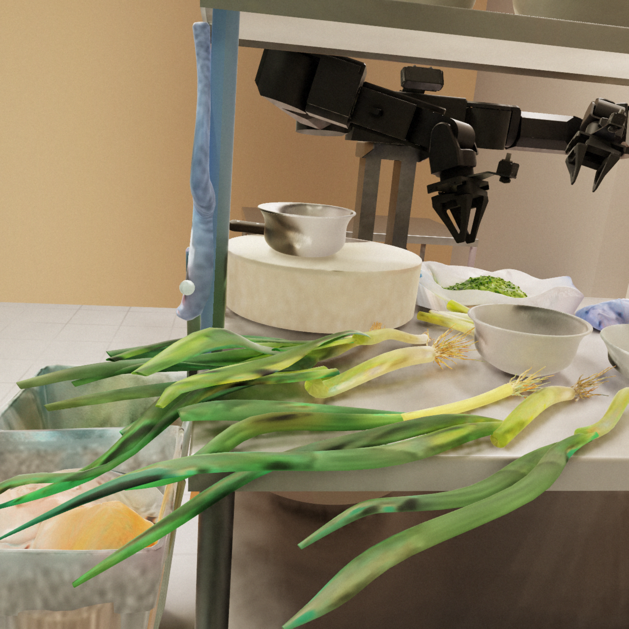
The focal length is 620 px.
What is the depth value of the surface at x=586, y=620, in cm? 88.6
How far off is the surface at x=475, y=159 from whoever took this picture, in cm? 103.5
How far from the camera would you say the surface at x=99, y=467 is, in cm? 61.7
